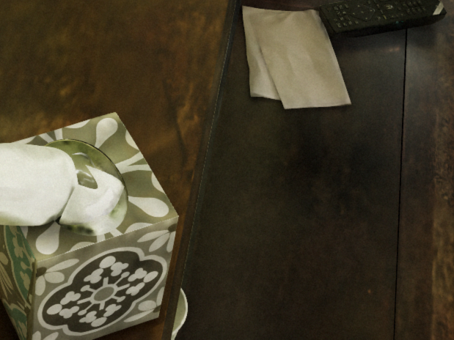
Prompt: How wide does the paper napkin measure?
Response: 0.11 metres

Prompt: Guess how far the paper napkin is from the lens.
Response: 1.58 metres

